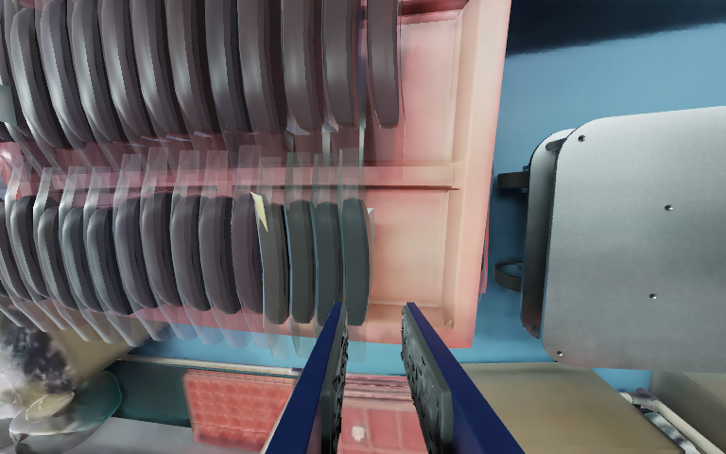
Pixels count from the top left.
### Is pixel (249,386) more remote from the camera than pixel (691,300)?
Yes.

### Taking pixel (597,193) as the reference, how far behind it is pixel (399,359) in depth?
Roughly 52.9 cm.

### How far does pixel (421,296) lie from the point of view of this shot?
Roughly 19.5 cm.

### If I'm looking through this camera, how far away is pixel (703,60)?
Roughly 63.4 cm.

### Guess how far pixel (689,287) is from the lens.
Roughly 42.5 cm.

